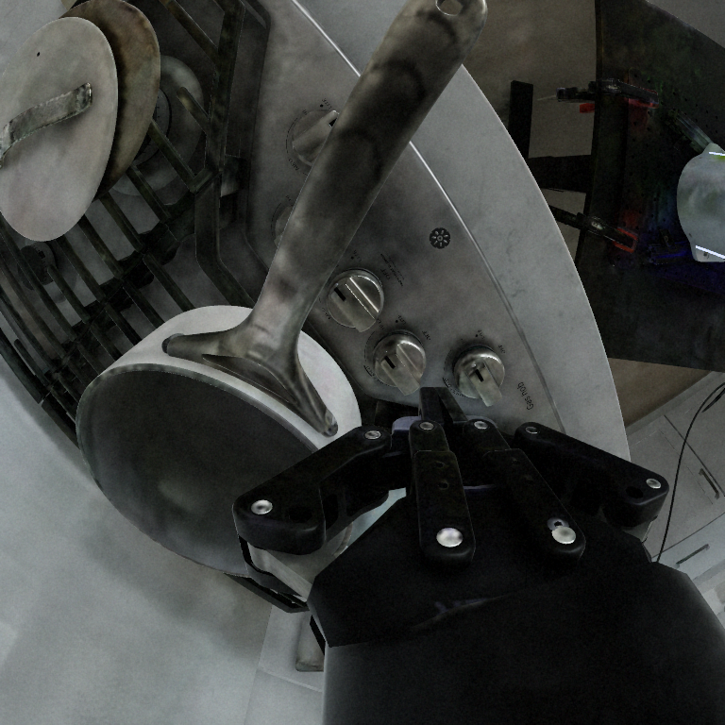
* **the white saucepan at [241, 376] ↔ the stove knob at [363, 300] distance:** 12 centimeters
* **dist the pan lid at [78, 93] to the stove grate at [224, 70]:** 12 centimeters
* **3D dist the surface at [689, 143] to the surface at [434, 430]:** 61 centimeters
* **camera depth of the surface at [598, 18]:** 28 centimeters
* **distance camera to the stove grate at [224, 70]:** 18 centimeters
